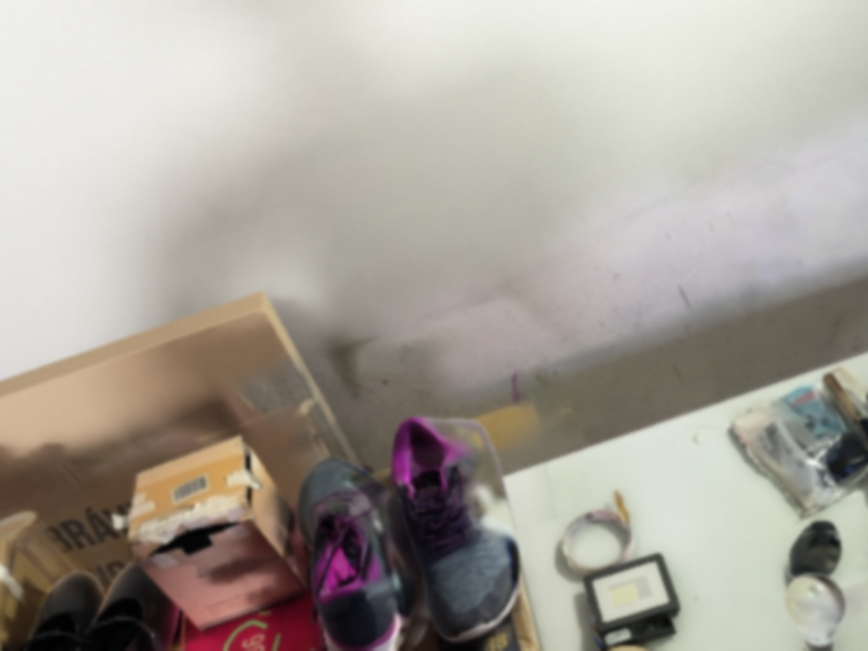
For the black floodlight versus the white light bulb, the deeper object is the black floodlight.
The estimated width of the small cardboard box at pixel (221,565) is 6.7 inches.
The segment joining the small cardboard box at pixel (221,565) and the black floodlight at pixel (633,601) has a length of 16.6 inches.
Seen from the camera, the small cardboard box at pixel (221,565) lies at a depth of 40.9 inches.
